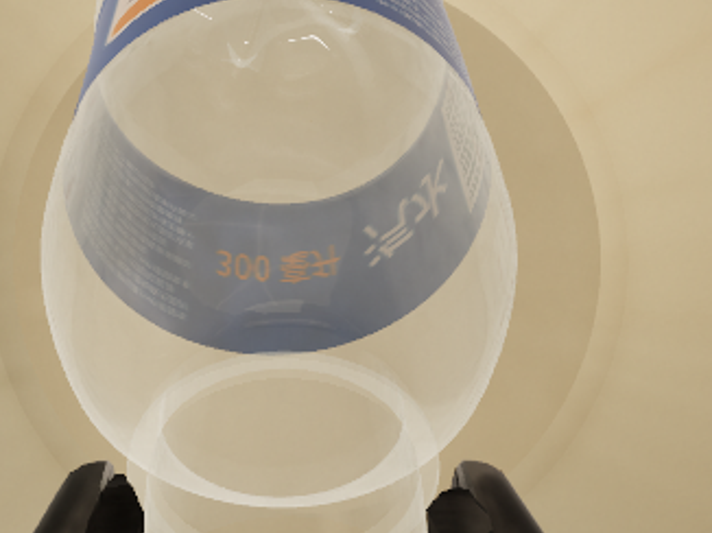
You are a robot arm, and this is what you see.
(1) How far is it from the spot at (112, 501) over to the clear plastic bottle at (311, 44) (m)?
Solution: Estimated: 0.056 m.
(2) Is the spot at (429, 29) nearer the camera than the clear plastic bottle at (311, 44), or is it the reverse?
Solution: It looks like the clear plastic bottle at (311, 44) is nearer.
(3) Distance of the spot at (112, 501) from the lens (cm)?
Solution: I'd estimate 10.2 cm.
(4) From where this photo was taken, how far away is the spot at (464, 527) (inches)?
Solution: That's 4.0 in.
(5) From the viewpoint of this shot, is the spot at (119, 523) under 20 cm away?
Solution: Yes
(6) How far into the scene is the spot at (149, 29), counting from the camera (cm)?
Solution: Close to 14.5 cm.
